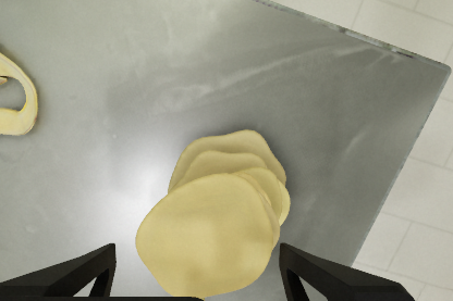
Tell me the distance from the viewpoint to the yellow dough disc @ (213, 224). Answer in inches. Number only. 7.2
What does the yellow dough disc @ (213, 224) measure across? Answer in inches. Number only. 3.0
